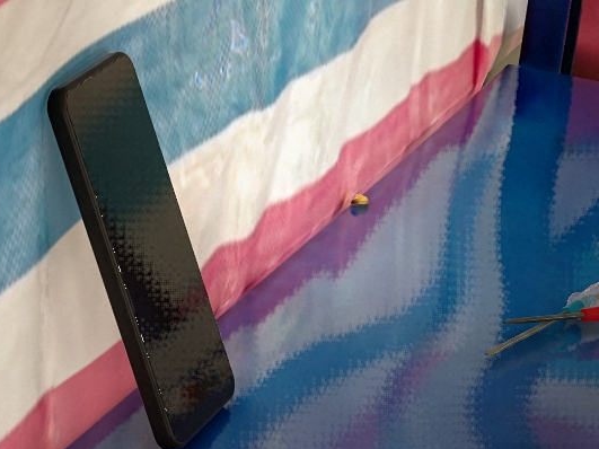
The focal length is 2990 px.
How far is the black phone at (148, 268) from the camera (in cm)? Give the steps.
Actual size ≈ 16.6 cm
Endpoints: (84, 69), (200, 429)
Apparent size = sqrt((200 - 84)^2 + (429 - 69)^2) = 378 px
Distance = focal length * actual size / apparent size = 2990 * 16.6 / 378 = 131.3 cm
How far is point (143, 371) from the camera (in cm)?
127.6
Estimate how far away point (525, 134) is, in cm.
174.4
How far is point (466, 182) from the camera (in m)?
1.657
